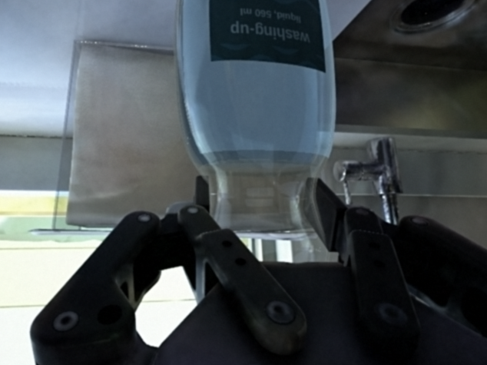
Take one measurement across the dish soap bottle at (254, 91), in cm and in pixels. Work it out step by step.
True size ≈ 8.2 cm
Endpoints: (176, 93), (335, 89)
Size in pixels = √((335 − 176)² + (93 − 89)²) = 159 px
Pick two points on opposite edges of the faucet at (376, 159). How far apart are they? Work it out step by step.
True size ≈ 11.0 cm
Endpoints: (373, 139), (382, 194)
Size in pixels = √((382 − 373)² + (194 − 139)²) = 56 px
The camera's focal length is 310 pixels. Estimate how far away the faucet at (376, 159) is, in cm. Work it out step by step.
Distance = focal length × true size ÷ size in pixels = 310 × 11.0 ÷ 56 = 60.9 cm
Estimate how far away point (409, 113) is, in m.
0.601
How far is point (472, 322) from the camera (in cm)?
9.6
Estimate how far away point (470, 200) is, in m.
0.720
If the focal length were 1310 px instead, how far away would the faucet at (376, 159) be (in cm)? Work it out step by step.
Distance = focal length × true size ÷ size in pixels = 1310 × 11.0 ÷ 56 = 257.3 cm
